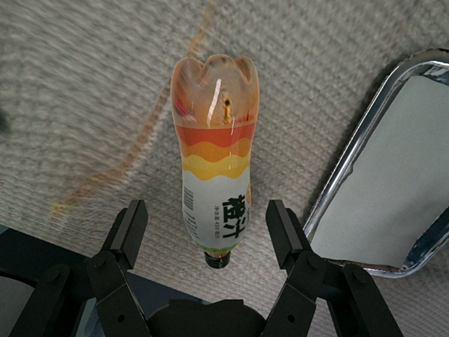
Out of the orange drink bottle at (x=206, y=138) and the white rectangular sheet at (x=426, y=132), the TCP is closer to the orange drink bottle.
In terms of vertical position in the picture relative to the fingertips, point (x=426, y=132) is further up.
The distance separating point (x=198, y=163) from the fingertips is 3.0 cm.
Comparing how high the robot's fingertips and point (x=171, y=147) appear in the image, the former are lower.
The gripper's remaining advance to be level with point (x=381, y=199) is 6.3 cm.
